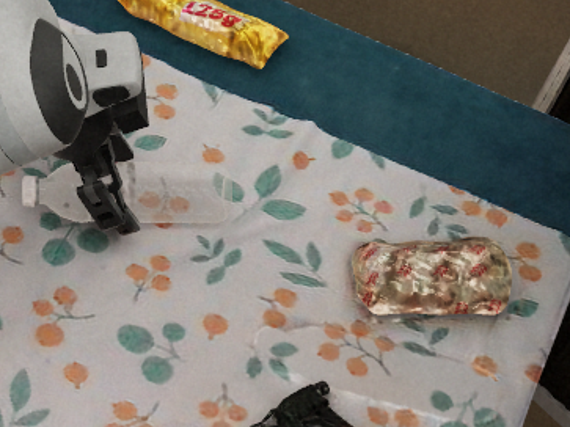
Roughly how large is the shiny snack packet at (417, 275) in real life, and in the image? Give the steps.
Physical size ≈ 16.3 cm
Opposite edges: (354, 275), (511, 275)
Apparent size = 511 - 354 = 157 px
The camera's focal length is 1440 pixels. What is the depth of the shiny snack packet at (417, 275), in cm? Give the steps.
Distance = focal length × physical size / apparent size = 1440 × 16.3 / 157 = 149.5 cm
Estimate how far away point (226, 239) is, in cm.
148.9
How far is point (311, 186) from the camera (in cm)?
154.4
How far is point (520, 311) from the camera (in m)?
1.49
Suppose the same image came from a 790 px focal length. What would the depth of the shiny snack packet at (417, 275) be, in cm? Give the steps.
Distance = focal length × physical size / apparent size = 790 × 16.3 / 157 = 82.0 cm
